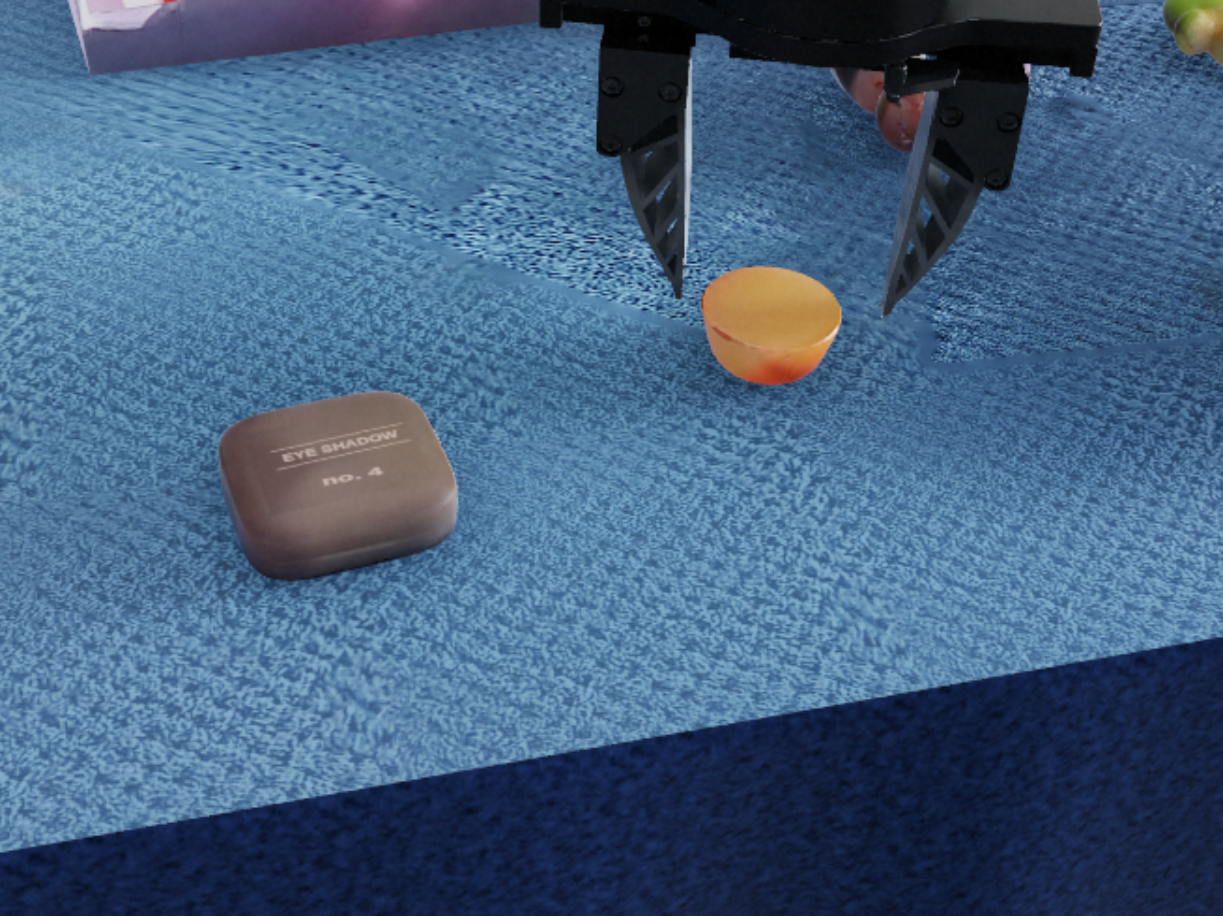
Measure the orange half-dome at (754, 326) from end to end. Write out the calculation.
Real span ≈ 3.8 cm
Endpoints: (705, 326), (839, 326)
Span in the image = 839 - 705 = 134 px
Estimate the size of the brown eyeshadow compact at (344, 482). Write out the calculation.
Real span ≈ 5.4 cm
Endpoints: (228, 509), (446, 459)
Span in the image = √((446 - 228)² + (509 - 459)²) = 224 px
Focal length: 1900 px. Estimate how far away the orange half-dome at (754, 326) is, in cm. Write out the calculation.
Depth = focal length · real span / span in the image = 1900 · 3.8 / 134 = 53.9 cm
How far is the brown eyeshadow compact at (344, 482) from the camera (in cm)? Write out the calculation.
Depth = focal length · real span / span in the image = 1900 · 5.4 / 224 = 45.8 cm
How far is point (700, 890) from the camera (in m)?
0.467
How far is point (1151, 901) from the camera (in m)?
0.529
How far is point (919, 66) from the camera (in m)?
0.478
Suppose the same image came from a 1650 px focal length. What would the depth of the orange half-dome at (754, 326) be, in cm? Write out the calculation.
Depth = focal length · real span / span in the image = 1650 · 3.8 / 134 = 46.8 cm
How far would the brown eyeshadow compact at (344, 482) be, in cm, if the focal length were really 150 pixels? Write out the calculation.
Depth = focal length · real span / span in the image = 150 · 5.4 / 224 = 3.6 cm
